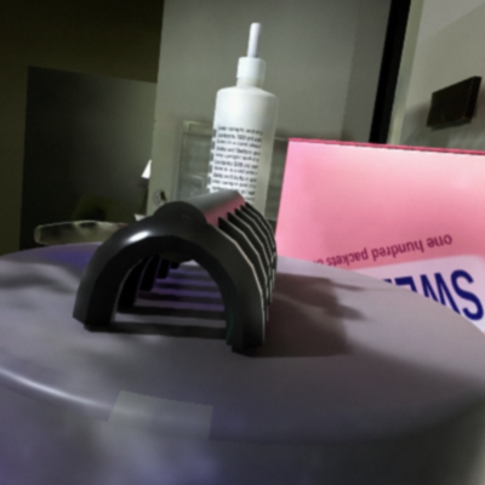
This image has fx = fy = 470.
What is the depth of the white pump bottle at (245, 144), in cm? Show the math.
Real size ≈ 7.6 cm
Endpoints: (212, 141), (272, 148)
Apparent size = sqrt((272 - 212)^2 + (148 - 141)^2) = 60 px
Depth = focal length * real size / apparent size = 470 * 7.6 / 60 = 59.5 cm
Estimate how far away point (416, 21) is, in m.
0.925
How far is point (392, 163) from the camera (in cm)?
19.9
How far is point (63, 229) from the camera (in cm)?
29.6
